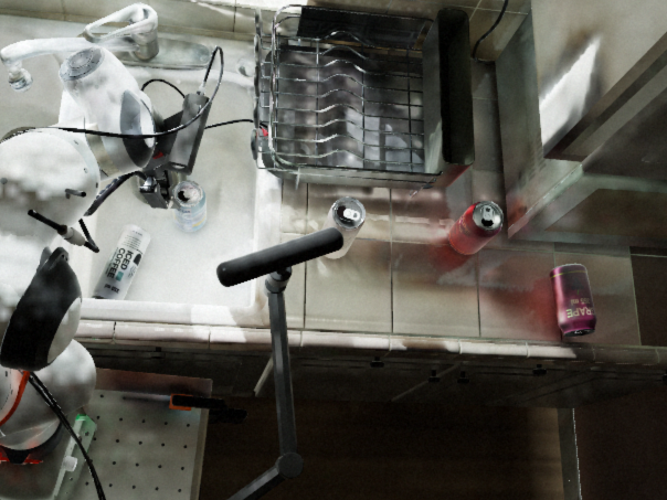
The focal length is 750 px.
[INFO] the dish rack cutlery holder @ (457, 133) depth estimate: 1.35 m
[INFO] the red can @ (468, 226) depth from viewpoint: 1.29 m
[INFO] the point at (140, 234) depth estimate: 1.44 m
